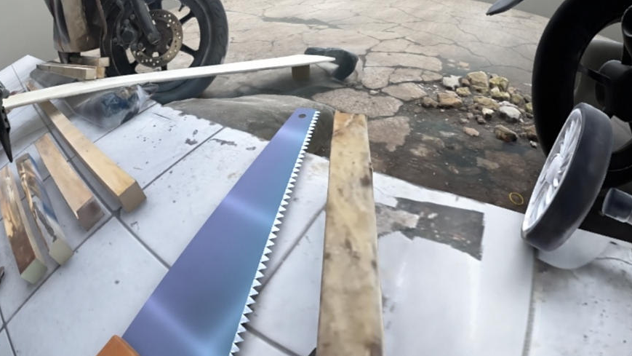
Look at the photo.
1. The gripper tips — how far from the stroller @ (x=566, y=162)?
20.1 cm
2. The gripper tips — how far from the offcut @ (x=37, y=263)?
31.9 cm
3. The gripper tips — how far from the light wooden strip @ (x=119, y=178)?
29.1 cm
